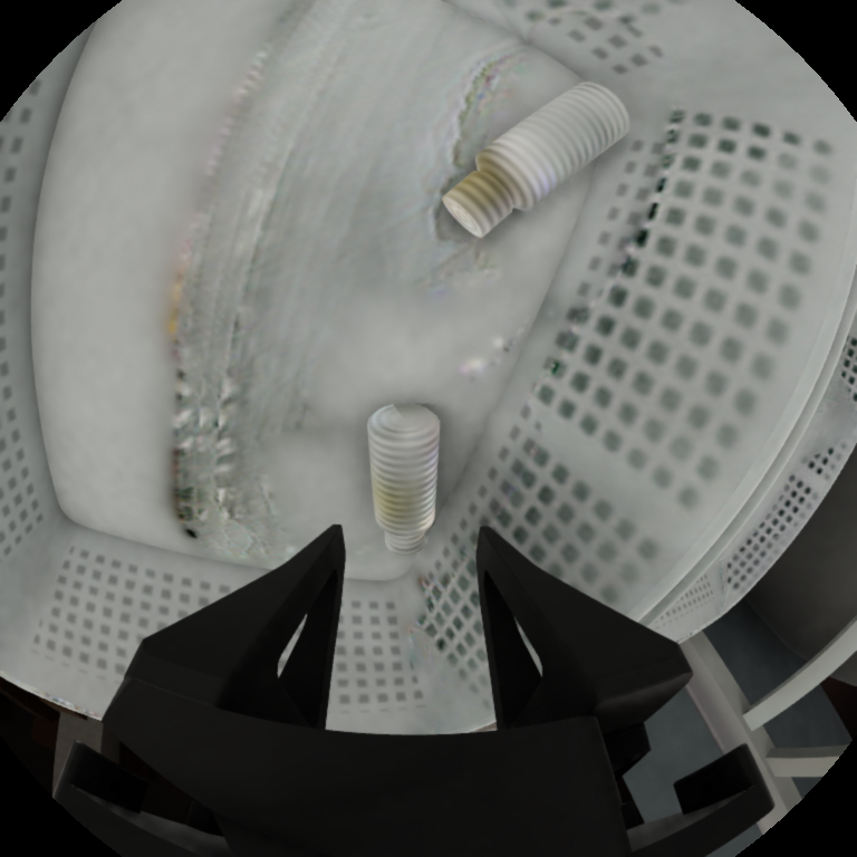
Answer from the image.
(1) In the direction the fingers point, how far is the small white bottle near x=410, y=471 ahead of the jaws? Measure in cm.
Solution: 3.0
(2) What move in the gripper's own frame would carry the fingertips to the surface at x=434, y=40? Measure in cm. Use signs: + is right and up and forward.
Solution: [0.9, 17.5, 3.7]
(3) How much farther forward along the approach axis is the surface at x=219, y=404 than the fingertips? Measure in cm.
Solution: 3.9
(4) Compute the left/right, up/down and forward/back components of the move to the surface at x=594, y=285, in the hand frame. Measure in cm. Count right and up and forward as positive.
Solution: [7.2, 8.0, 4.4]
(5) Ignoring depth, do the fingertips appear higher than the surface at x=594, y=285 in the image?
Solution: no
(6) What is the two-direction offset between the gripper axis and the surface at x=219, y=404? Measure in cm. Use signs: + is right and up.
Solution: [-8.0, 3.5]
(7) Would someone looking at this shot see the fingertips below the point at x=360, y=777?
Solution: no
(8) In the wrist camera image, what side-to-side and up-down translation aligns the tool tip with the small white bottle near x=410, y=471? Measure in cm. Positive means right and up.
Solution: [0.0, 0.8]
